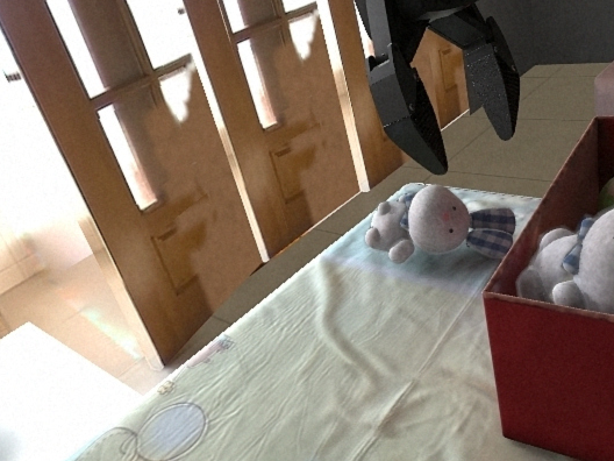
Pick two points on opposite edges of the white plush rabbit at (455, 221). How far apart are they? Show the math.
True size ≈ 15.6 cm
Edges: (368, 227), (516, 217)
Size in the image = √((516 - 368)² + (227 - 217)²) = 148 px
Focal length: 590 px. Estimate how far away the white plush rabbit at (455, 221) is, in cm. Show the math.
Depth = focal length · true size / size in the image = 590 · 15.6 / 148 = 62.2 cm
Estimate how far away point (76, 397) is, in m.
0.887
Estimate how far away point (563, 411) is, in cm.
37.7
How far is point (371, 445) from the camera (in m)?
0.446
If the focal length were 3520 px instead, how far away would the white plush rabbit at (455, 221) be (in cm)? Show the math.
Depth = focal length · true size / size in the image = 3520 · 15.6 / 148 = 371.0 cm
